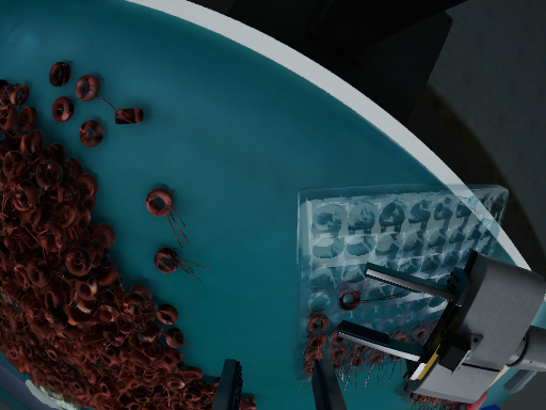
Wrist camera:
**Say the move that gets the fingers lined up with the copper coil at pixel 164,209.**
left 101 millimetres, up 70 millimetres

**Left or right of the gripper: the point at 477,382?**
right

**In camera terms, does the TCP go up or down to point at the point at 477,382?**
down

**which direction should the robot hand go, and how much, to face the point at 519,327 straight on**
right 233 millimetres, down 28 millimetres

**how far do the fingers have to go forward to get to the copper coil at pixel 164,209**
111 millimetres

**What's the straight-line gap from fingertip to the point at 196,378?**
278 millimetres

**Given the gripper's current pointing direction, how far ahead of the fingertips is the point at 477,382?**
19 millimetres

